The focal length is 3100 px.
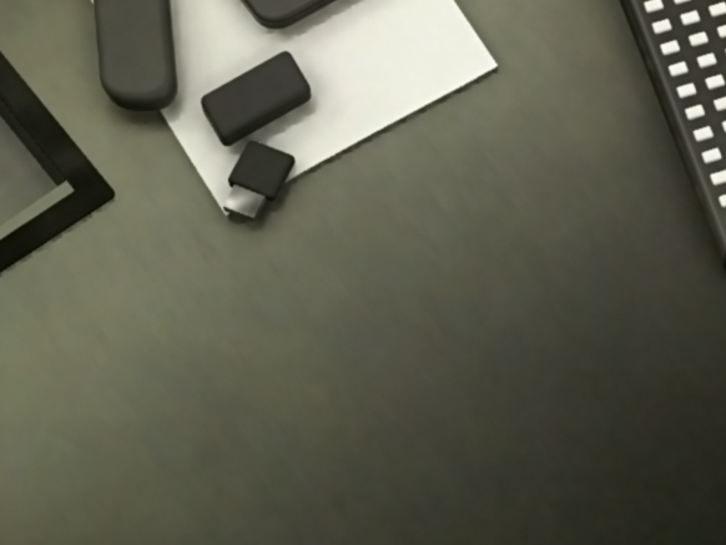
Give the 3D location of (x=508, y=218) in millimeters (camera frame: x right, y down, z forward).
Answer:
(62, -23, 1315)

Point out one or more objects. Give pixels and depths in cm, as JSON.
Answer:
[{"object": "black remote", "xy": [711, 101], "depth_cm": 130.7}, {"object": "small plug", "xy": [262, 182], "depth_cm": 131.8}]

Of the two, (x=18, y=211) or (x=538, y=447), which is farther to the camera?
(x=18, y=211)

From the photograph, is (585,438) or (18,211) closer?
(585,438)

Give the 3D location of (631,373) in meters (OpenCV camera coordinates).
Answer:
(0.112, 0.042, 1.285)

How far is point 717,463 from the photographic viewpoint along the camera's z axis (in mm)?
1268

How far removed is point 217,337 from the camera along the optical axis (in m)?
1.303

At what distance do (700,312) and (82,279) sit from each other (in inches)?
10.27

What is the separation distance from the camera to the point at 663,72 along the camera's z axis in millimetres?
1312

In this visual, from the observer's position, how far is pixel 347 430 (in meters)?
1.283

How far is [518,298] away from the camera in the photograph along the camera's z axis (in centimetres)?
130.1

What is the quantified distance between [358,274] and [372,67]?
3.77 inches

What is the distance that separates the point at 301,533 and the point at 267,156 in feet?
0.545

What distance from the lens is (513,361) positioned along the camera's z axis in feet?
4.234

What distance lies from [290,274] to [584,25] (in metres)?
0.171

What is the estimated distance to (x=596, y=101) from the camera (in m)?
1.333

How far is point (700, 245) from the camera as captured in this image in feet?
4.282
